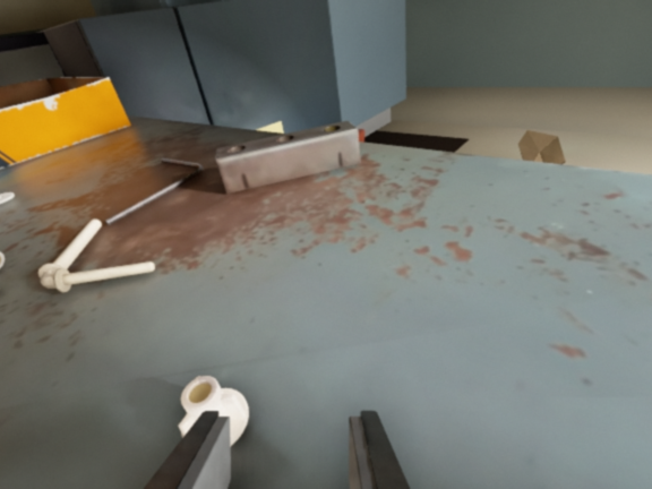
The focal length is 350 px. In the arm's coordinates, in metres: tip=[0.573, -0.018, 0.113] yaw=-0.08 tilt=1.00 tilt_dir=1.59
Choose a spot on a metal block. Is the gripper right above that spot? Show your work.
Metal block: at (257, 161)
Going straight down, the gripper lands at: (305, 486)
Offset right in the image ≈ -0.044 m
Offset up in the image ≈ 0.226 m
Image right, in the arm's axes = (cos(yaw), sin(yaw)) = (cos(-0.08), sin(-0.08)) = (0.997, -0.080)
Image up, in the arm's axes = (-sin(yaw), cos(yaw)) = (0.080, 0.997)
Move = offset right · image right + offset up · image up = -0.044 · (0.997, -0.080) + 0.226 · (0.080, 0.997) = (-0.026, 0.229) m
Goal = tip + move = (0.573, -0.018) + (-0.026, 0.229) = (0.547, 0.211) m
Distance to move = √((-0.026)² + 0.229²) = 0.230 m
Lined up (within 0.02 m)? 0.230 ≥ 0.02, so no
